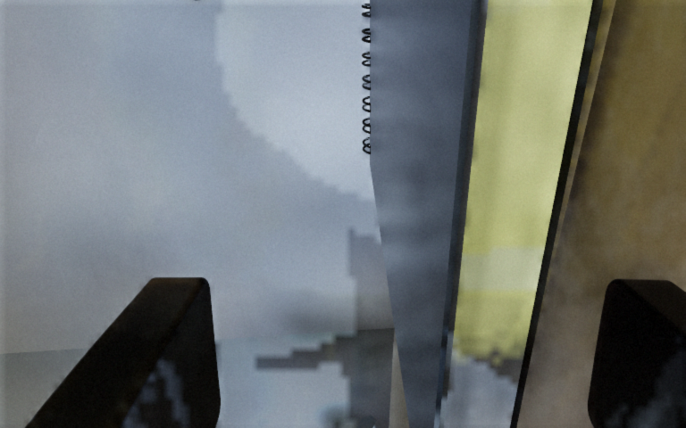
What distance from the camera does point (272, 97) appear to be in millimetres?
1337

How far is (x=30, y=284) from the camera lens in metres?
1.539

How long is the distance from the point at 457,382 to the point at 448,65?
0.037m

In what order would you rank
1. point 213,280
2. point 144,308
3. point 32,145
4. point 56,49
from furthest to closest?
point 213,280 > point 32,145 > point 56,49 > point 144,308

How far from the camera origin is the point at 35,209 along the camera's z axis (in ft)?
4.681

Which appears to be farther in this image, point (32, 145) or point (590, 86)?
point (32, 145)

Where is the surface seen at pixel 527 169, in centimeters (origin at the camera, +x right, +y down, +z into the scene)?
(1.8, -0.4, 4.9)

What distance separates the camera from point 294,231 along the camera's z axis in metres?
1.533

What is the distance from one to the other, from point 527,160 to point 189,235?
5.039ft

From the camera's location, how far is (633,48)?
66mm

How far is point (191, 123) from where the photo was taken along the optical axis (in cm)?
135.1

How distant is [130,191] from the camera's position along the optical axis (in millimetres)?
1426

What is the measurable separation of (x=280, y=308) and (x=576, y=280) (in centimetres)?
162.6

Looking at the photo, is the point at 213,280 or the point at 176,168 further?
the point at 213,280

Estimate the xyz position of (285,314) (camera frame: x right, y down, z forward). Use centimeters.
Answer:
(-19.0, 33.1, 167.7)

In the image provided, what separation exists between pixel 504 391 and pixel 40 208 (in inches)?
63.58

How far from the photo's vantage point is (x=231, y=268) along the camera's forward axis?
157.6 centimetres
